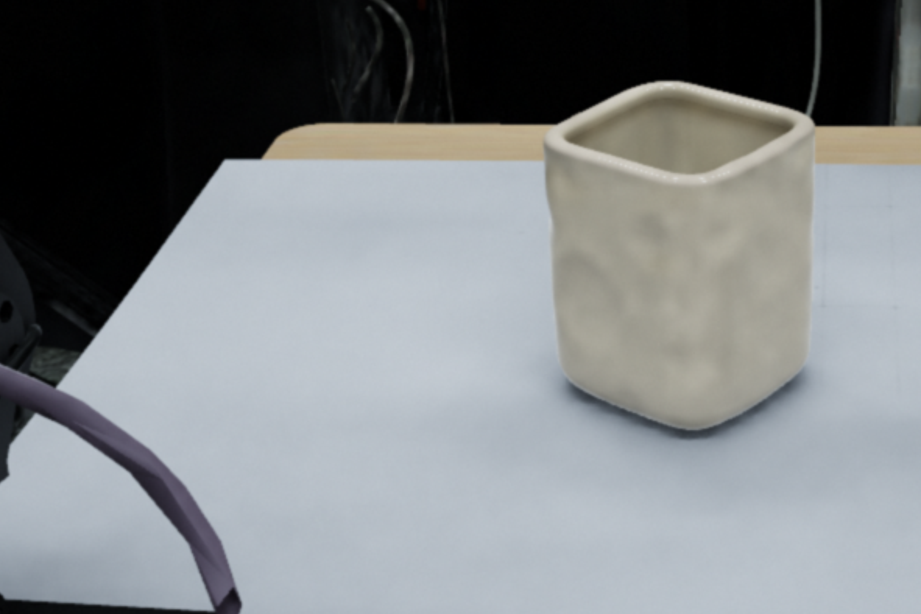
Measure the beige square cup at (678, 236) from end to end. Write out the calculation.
True span ≈ 13.7 cm
Opposite edges: (678, 81), (678, 428)
Span in the image = 428 - 81 = 347 px
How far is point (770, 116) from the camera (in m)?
0.655
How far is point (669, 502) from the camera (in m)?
0.617
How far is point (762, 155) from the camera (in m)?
0.617
